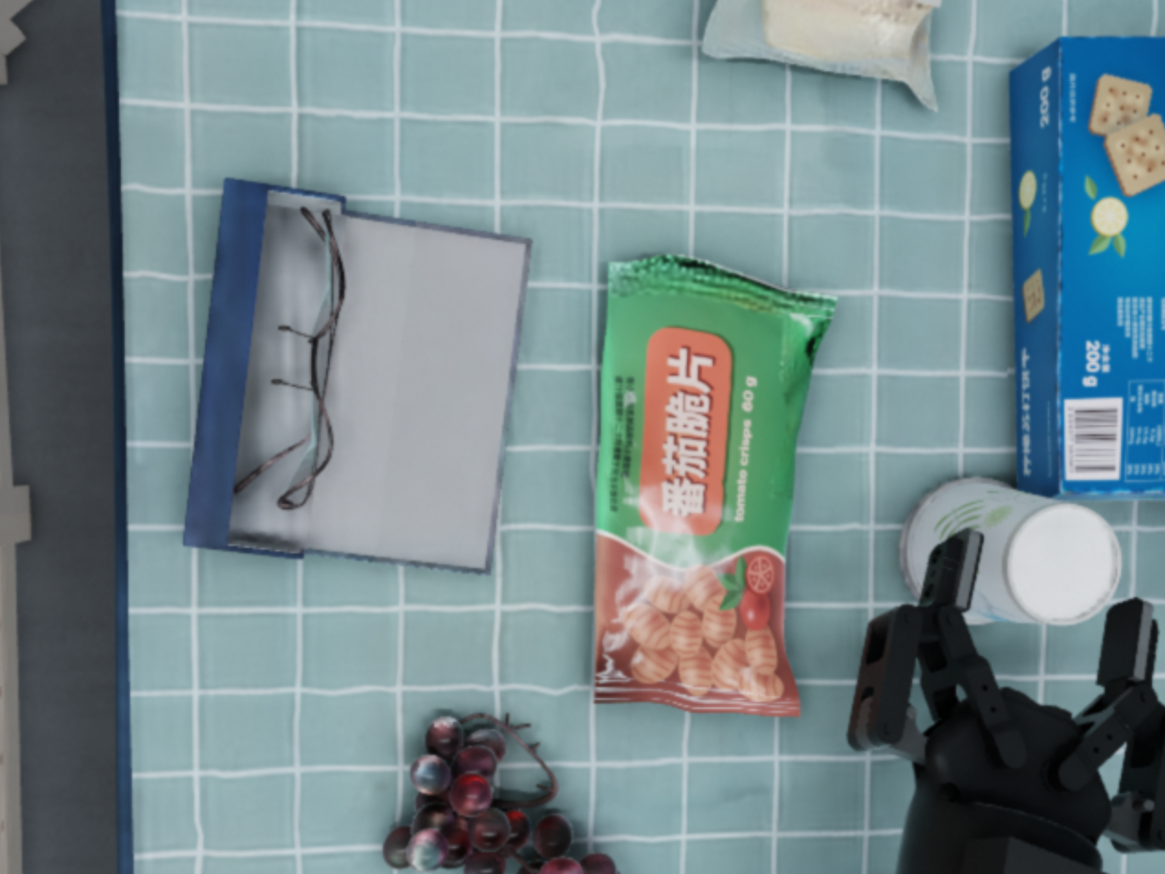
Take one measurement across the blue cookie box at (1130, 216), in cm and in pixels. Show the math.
Physical size ≈ 21.0 cm
Edge pixels: (1130, 36), (1130, 500)
Size in the image = 500 − 36 = 464 px
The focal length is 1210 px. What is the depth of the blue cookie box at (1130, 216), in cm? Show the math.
Distance from the camera = focal length × physical size ÷ size in the image = 1210 × 21.0 ÷ 464 = 54.8 cm
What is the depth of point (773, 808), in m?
0.603
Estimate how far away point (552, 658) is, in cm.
58.4
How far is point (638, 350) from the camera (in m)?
0.555
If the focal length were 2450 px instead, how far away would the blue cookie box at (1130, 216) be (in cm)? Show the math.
Distance from the camera = focal length × physical size ÷ size in the image = 2450 × 21.0 ÷ 464 = 110.9 cm
